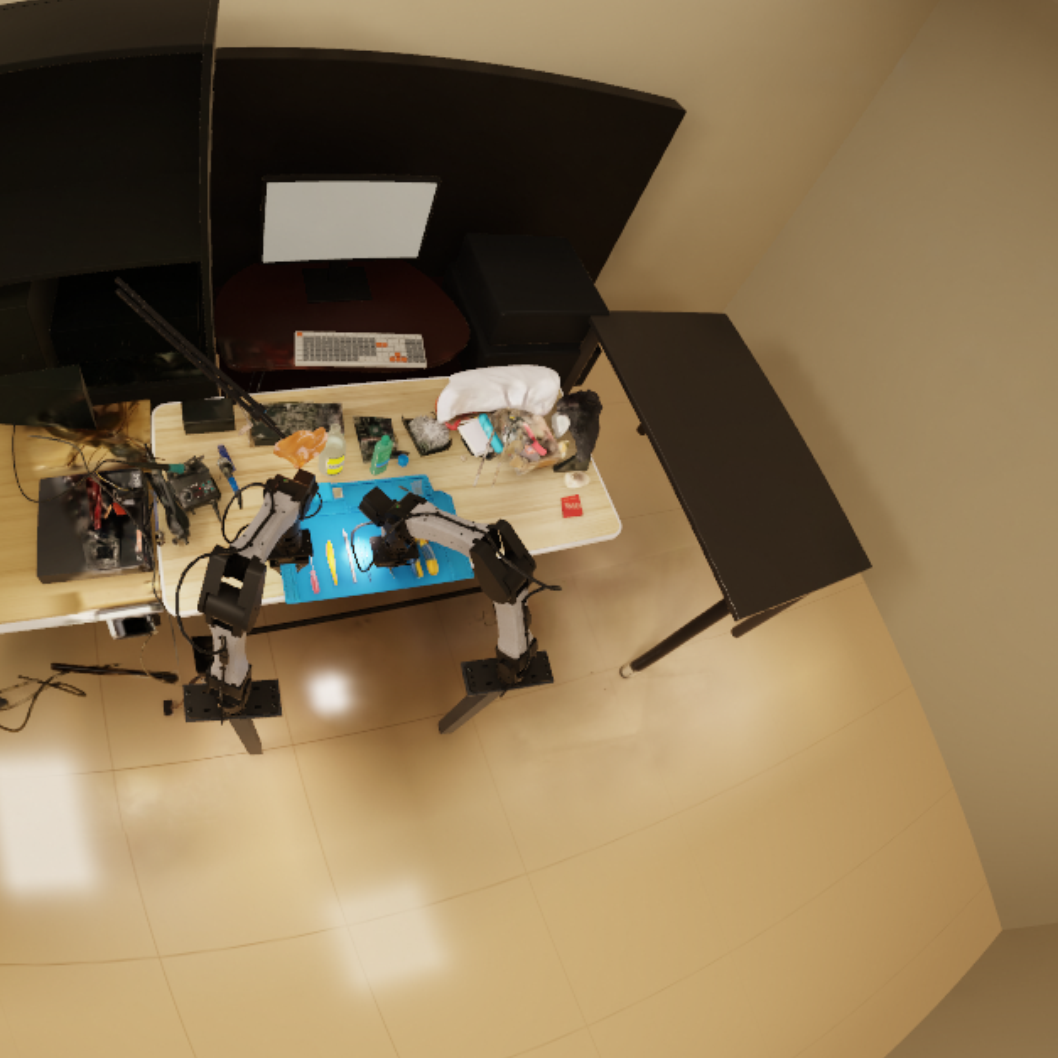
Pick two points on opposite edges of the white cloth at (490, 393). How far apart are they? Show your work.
Physical size ≈ 35.7 cm
Endpoints: (438, 398), (558, 388)
Size in pixels = √((558 - 438)² + (398 - 388)²) = 120 px
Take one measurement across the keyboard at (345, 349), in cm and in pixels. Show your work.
Physical size ≈ 40.4 cm
Endpoints: (295, 348), (424, 351)
Size in pixels = √((424 - 295)² + (351 - 348)²) = 129 px
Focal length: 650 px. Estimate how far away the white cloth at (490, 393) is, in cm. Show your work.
Depth = focal length × physical size / size in pixels = 650 × 35.7 / 120 = 193.4 cm
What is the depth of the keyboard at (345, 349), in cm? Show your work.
Depth = focal length × physical size / size in pixels = 650 × 40.4 / 129 = 203.6 cm
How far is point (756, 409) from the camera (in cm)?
222.0
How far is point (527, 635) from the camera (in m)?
1.26
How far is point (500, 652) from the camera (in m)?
1.32
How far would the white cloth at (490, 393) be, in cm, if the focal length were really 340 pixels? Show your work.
Depth = focal length × physical size / size in pixels = 340 × 35.7 / 120 = 101.2 cm
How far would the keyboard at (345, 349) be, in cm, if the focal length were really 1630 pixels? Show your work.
Depth = focal length × physical size / size in pixels = 1630 × 40.4 / 129 = 510.5 cm
